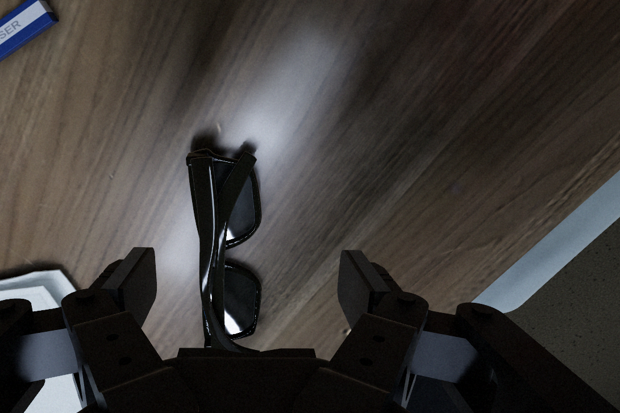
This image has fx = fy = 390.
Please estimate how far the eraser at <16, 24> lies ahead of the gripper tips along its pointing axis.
67 millimetres
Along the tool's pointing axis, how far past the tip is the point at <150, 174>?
87 millimetres
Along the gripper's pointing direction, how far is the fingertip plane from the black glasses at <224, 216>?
65 millimetres
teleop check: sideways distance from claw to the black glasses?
Left: 14 millimetres
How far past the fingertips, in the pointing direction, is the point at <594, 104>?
79 millimetres
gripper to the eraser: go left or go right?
Left
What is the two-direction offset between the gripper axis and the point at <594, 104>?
Right: 192 millimetres, up: 61 millimetres
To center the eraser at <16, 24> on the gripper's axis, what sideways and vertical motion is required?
Left: 109 millimetres, up: 98 millimetres
